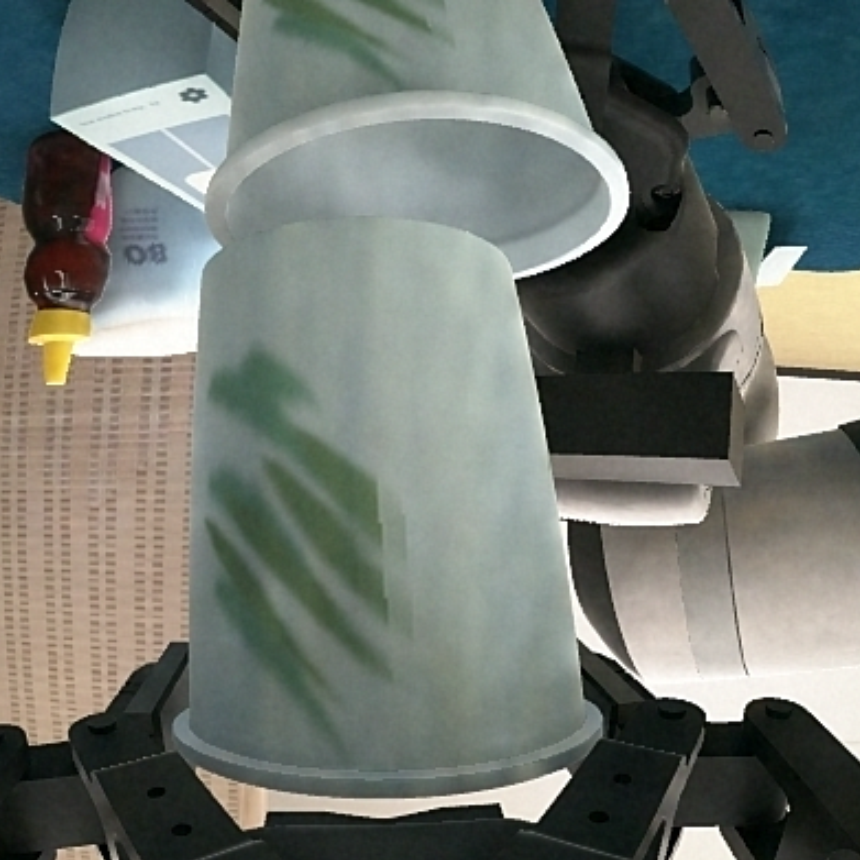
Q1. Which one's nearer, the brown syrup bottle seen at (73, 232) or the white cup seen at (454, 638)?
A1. The white cup

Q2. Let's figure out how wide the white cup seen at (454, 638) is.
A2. 55 millimetres

